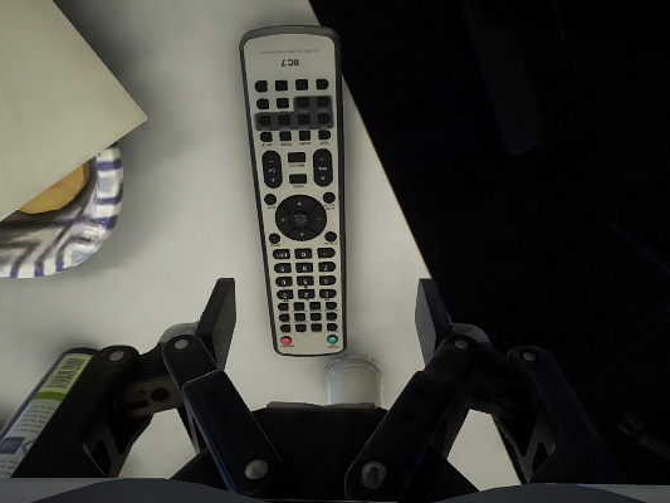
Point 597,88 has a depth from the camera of 984 mm.
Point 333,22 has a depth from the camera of 918 mm.
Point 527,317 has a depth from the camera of 1272 mm.
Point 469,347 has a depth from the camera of 143 mm.
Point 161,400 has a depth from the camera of 146 mm.
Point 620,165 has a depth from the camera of 1066 mm.
